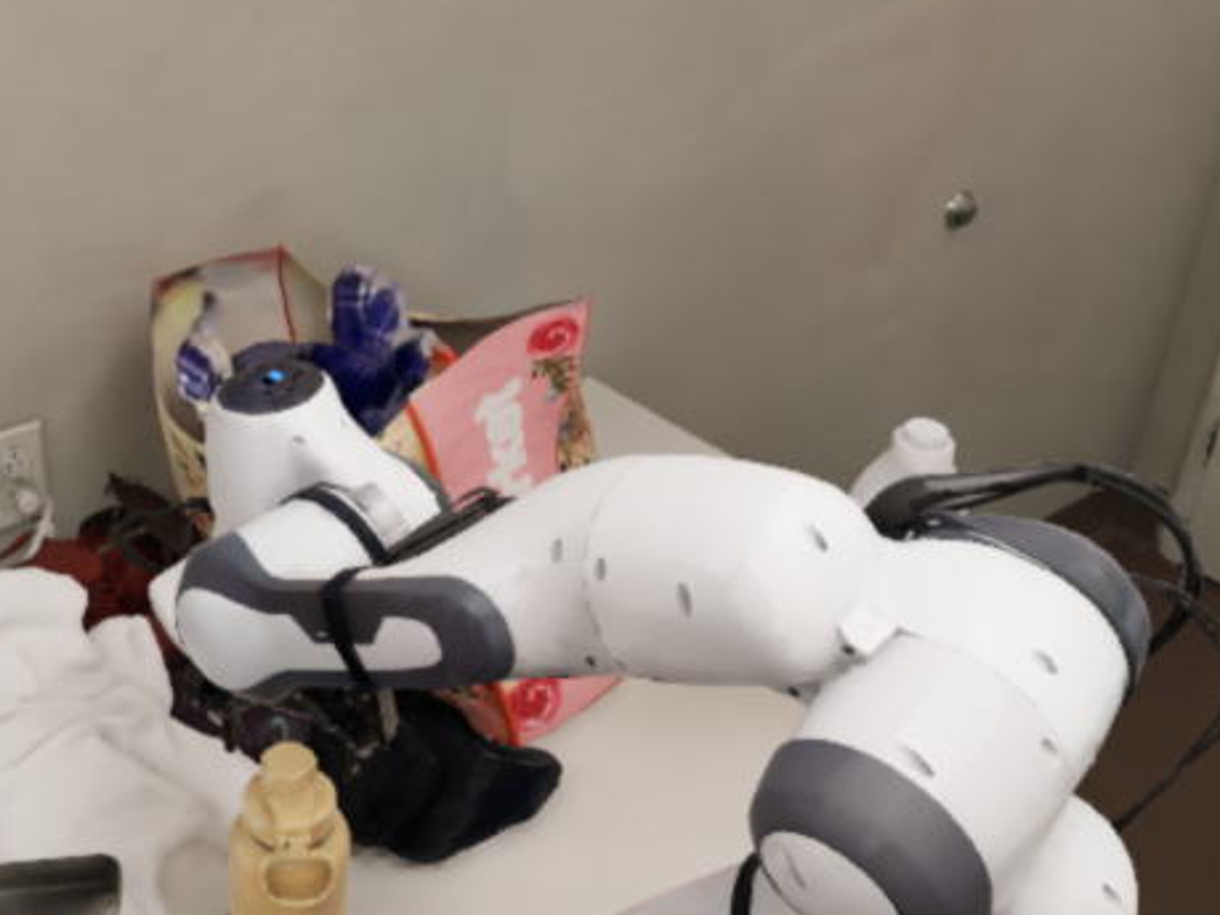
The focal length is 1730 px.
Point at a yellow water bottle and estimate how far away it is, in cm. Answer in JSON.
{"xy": [269, 889], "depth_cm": 126.3}
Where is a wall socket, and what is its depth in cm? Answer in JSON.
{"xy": [14, 466], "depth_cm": 177.6}
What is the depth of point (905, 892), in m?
0.688
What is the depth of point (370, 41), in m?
1.843
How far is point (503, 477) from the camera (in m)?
1.606
